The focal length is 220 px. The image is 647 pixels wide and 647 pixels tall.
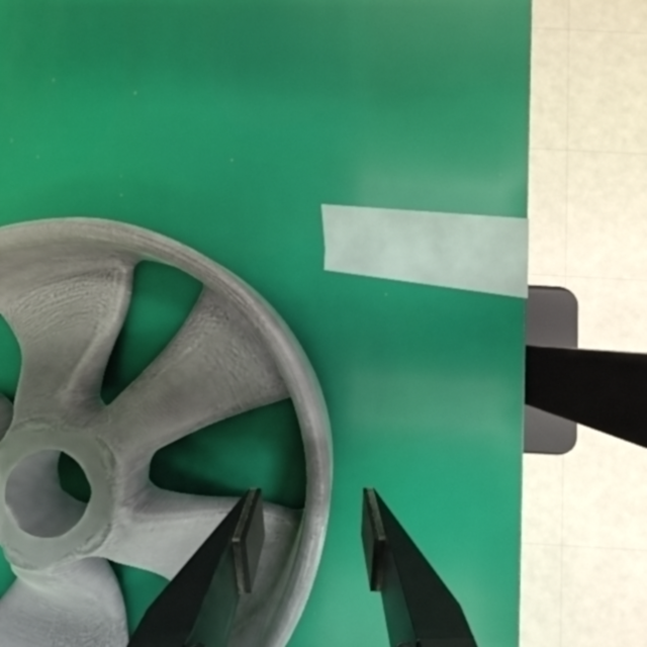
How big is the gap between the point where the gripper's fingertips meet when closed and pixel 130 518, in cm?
10.0

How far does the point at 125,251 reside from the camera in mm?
134

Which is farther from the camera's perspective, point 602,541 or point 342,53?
point 602,541

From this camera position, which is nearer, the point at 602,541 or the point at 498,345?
the point at 498,345

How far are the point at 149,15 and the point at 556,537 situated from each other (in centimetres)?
183.7

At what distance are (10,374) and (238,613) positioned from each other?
8.74 inches

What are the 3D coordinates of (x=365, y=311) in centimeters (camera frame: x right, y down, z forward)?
(3.0, -0.8, 15.5)

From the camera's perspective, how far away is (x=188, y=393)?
0.136 metres

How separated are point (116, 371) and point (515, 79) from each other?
1.172 ft

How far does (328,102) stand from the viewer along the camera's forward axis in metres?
0.161

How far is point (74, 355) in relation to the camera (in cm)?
13.0

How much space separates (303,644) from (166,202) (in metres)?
0.319

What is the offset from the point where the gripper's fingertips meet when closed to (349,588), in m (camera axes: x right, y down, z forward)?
(0.022, 0.096, 0.049)

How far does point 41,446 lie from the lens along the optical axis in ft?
0.373

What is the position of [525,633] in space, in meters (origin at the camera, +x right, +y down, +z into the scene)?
(0.878, 1.348, 0.954)

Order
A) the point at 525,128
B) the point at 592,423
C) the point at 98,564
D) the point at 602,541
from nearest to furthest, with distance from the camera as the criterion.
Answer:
the point at 98,564 → the point at 525,128 → the point at 592,423 → the point at 602,541

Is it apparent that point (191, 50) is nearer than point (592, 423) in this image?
Yes

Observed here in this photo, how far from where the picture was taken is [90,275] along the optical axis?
0.481 feet

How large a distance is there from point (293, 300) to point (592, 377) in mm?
634

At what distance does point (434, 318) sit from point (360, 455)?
4.26 inches

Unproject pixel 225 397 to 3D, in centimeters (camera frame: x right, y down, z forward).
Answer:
(-6.4, 4.9, 14.4)

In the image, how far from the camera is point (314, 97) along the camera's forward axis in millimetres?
161

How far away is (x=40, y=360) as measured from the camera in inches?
5.11

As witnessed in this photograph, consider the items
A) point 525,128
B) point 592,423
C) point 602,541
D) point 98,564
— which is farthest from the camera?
point 602,541

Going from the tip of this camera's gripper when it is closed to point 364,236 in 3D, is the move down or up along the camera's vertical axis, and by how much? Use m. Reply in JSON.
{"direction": "up", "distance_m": 0.147}

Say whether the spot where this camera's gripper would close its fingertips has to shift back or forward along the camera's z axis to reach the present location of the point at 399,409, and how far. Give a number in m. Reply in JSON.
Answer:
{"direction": "forward", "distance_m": 0.053}

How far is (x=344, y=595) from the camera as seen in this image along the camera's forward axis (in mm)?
148
